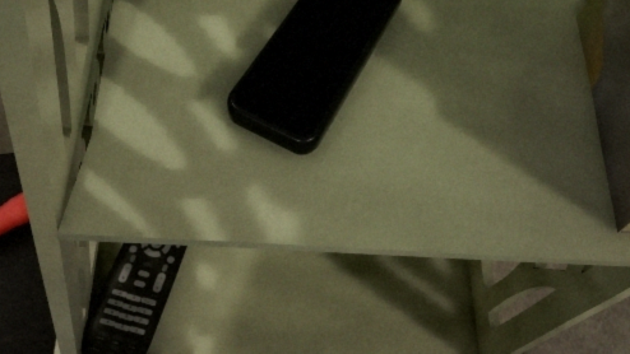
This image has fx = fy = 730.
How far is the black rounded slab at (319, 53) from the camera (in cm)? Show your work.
True size ≈ 5.8 cm
Endpoints: (276, 29), (358, 76)
Apparent size = √((358 − 276)² + (76 − 29)²) = 95 px
Depth = focal length × true size ÷ apparent size = 730 × 5.8 ÷ 95 = 44.6 cm
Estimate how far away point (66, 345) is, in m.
0.544
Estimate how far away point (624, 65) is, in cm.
48.7
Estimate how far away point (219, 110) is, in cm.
42.6
